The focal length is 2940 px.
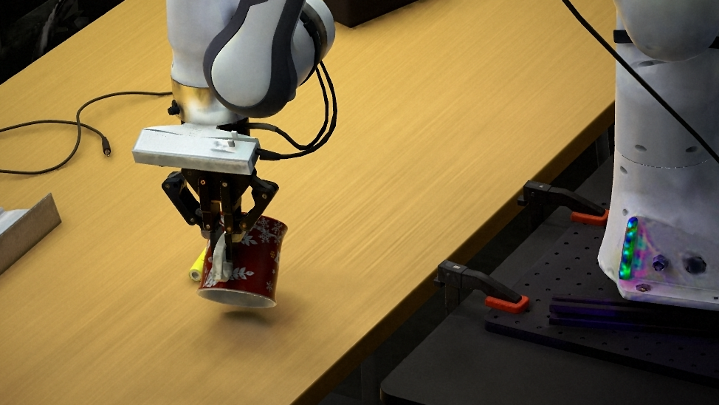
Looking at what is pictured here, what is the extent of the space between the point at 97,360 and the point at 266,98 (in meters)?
0.433

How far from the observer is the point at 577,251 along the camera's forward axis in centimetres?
327.7

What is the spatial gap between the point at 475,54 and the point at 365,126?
25.0 centimetres

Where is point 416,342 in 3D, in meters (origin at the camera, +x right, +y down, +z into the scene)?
(0.092, 0.224, 4.721)

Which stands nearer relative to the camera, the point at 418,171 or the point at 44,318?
the point at 44,318

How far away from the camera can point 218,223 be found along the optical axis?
10.748ft

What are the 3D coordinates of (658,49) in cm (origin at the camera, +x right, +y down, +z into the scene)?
(29.7, -15.1, 292.4)

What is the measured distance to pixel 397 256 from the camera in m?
3.473

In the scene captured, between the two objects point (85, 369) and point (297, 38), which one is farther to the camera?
point (85, 369)

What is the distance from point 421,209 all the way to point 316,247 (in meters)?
0.152

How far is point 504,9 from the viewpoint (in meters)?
4.071

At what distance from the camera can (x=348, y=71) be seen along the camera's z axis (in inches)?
154.30

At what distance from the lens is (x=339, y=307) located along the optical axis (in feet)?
11.065

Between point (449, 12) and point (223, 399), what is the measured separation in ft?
3.357

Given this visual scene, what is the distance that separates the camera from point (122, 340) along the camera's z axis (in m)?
3.328

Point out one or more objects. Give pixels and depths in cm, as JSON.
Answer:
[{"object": "black cable", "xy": [106, 143], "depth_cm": 374.0}]

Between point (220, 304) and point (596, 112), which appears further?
point (596, 112)

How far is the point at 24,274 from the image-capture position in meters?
3.471
